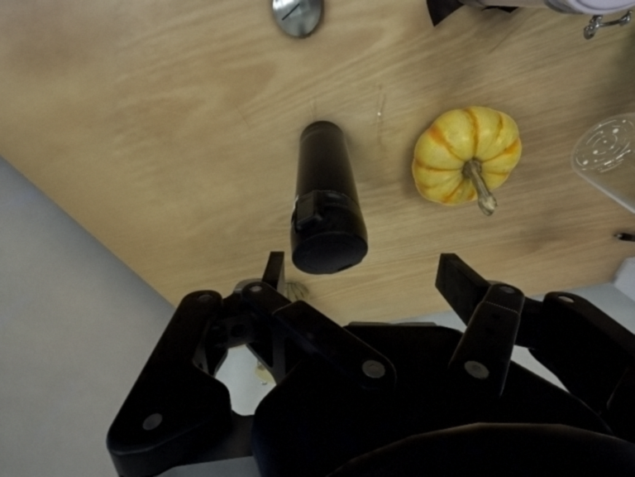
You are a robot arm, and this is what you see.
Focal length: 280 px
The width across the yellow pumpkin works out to 11.7 centimetres.
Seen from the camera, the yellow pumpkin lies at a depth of 31.7 centimetres.
